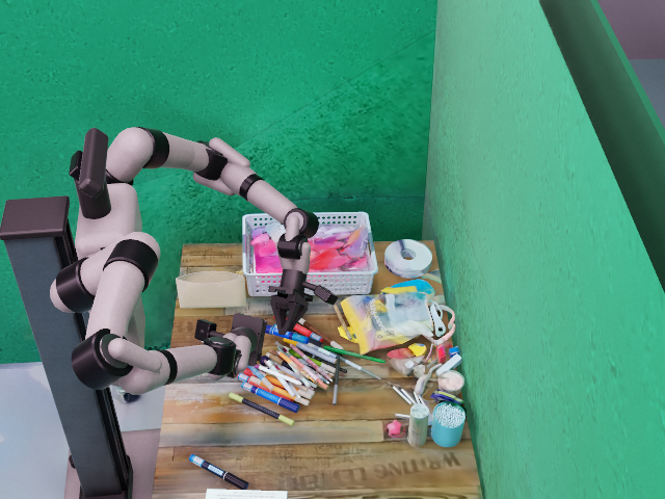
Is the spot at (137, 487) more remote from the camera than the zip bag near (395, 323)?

yes

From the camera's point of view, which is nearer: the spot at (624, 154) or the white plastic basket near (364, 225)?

spot at (624, 154)

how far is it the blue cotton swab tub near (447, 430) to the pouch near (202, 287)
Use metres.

0.69

